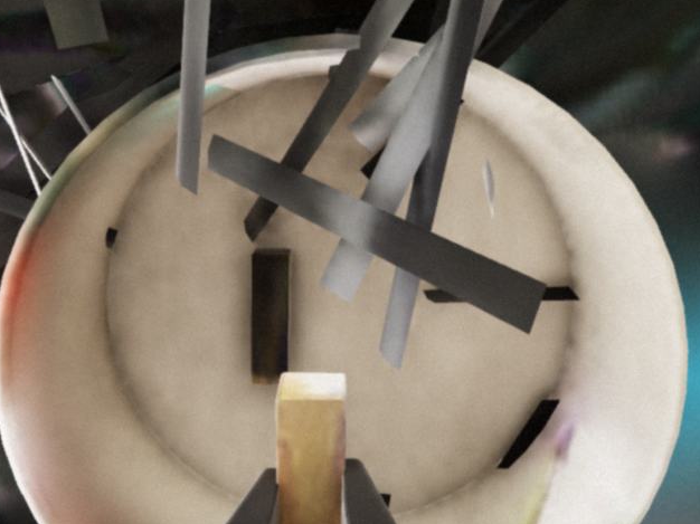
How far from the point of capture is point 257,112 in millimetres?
185

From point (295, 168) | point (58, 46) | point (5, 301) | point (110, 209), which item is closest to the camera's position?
point (58, 46)

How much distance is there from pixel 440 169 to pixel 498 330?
0.358 ft

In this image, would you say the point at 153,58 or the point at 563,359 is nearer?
the point at 153,58

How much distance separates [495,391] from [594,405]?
0.034 m

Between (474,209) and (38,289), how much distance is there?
0.121 m

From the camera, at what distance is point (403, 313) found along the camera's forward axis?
4.54 inches

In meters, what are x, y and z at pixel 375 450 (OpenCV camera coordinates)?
(0.008, 0.062, 0.210)

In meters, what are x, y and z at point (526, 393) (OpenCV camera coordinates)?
(0.057, 0.042, 0.206)

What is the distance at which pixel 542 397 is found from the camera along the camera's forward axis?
206 millimetres

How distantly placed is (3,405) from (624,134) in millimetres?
180

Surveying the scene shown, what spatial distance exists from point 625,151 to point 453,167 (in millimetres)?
53

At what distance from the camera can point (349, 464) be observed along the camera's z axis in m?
0.104

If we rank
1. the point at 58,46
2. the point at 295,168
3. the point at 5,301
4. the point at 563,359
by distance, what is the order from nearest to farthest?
the point at 58,46 → the point at 5,301 → the point at 295,168 → the point at 563,359

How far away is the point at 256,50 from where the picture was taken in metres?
0.124

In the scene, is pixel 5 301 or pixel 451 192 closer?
pixel 5 301

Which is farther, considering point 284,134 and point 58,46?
point 284,134

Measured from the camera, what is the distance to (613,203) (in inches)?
5.60

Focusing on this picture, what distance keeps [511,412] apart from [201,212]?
0.384ft

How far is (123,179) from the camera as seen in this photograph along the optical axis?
0.173 m

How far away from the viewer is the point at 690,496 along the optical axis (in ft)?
0.717

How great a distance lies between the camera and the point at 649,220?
0.435 feet

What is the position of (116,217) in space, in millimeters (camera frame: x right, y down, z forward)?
(-69, -13, 189)
